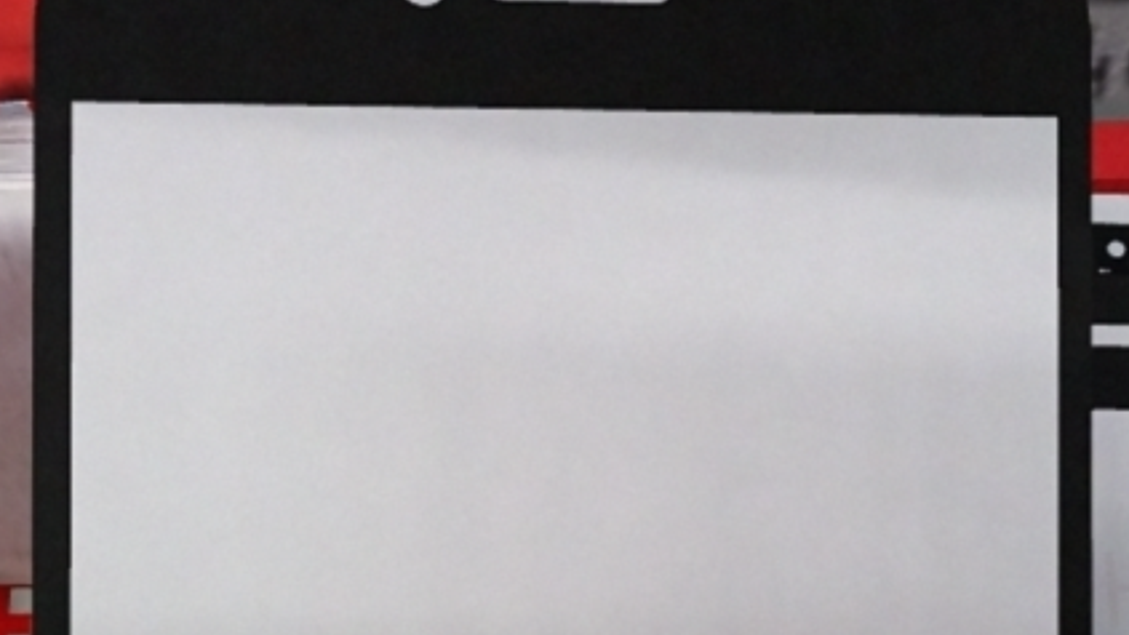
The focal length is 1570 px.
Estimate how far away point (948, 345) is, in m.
0.108
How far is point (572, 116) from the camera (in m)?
0.105
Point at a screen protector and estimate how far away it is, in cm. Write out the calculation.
Pixel: (388, 513)
Edges: (32, 618), (1094, 618)
Span in pixels = 1094 - 32 = 1062 px
True span ≈ 7.1 cm
Distance from the camera = focal length · true span / span in pixels = 1570 · 7.1 / 1062 = 10.5 cm
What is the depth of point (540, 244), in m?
0.105
